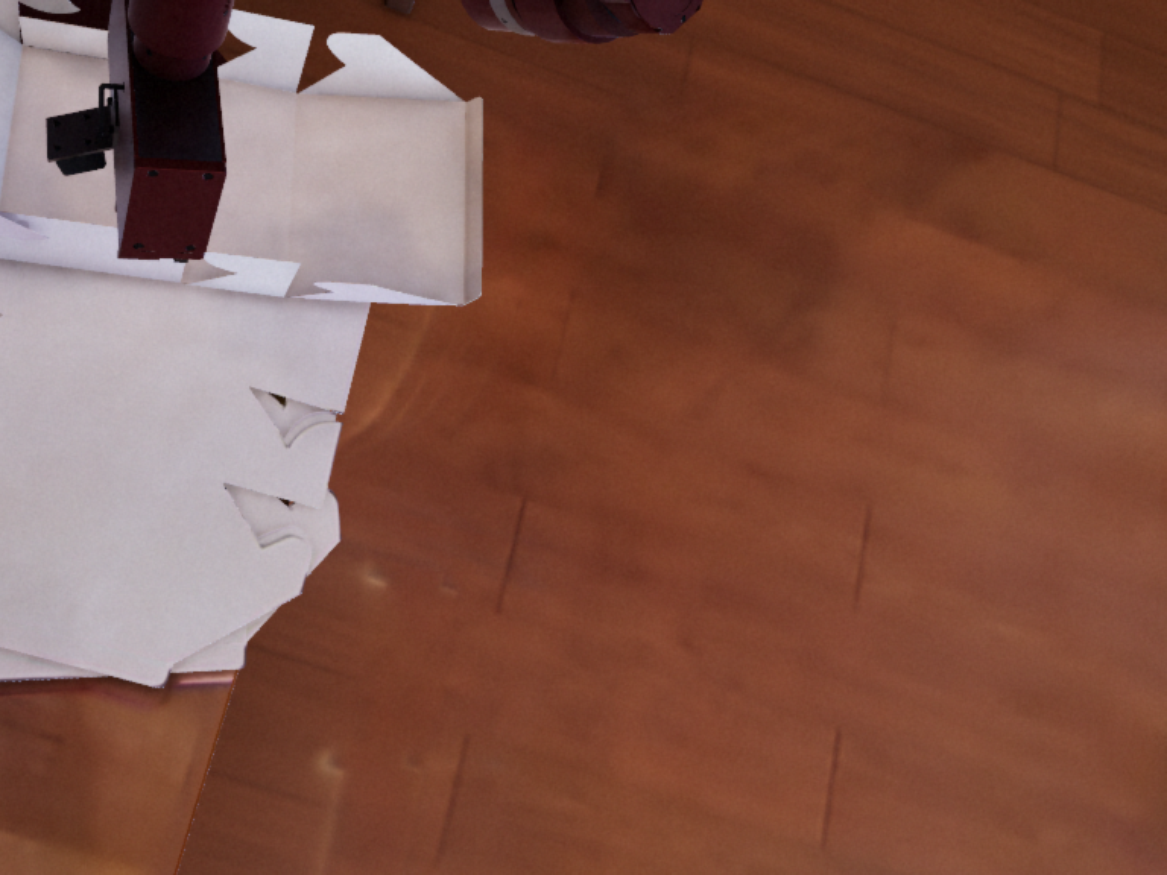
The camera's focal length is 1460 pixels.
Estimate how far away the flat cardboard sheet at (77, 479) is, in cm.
93.1
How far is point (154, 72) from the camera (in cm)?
69.1
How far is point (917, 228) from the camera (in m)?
2.079
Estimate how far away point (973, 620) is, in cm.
187.8
